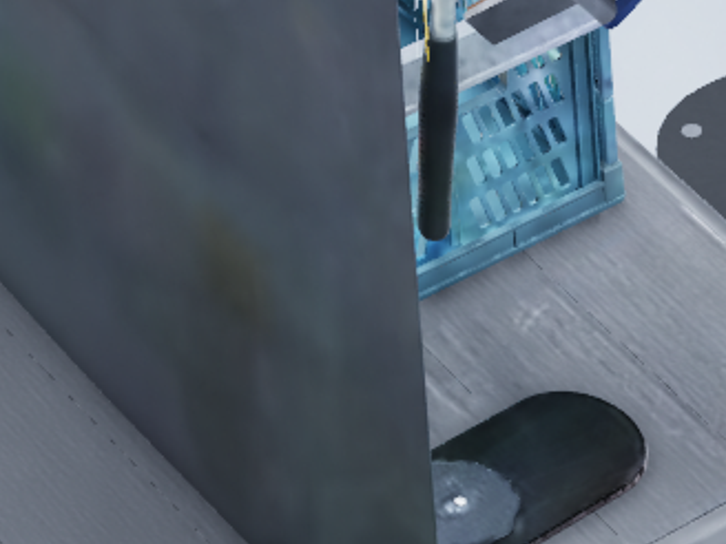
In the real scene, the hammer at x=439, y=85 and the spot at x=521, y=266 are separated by 0.25 m, point to point.
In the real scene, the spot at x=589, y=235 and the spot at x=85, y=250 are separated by 0.27 m, point to point.
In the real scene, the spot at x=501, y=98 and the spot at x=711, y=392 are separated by 0.24 m, point to point.
